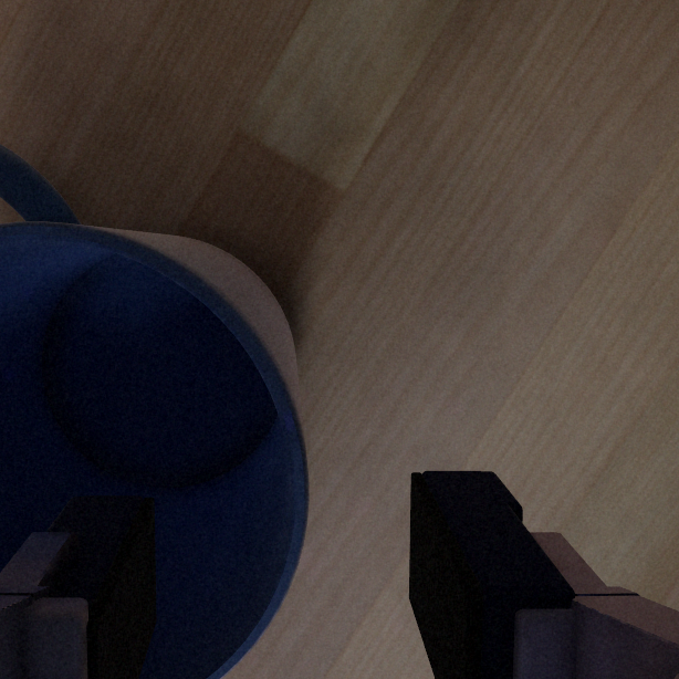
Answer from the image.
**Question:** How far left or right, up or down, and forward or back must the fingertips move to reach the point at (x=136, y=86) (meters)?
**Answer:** left 0.042, up 0.084, forward 0.118

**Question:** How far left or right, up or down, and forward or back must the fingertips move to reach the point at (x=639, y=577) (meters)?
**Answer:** right 0.105, down 0.059, forward 0.111

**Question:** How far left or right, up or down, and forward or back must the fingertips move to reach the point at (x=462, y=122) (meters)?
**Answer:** right 0.051, up 0.074, forward 0.112

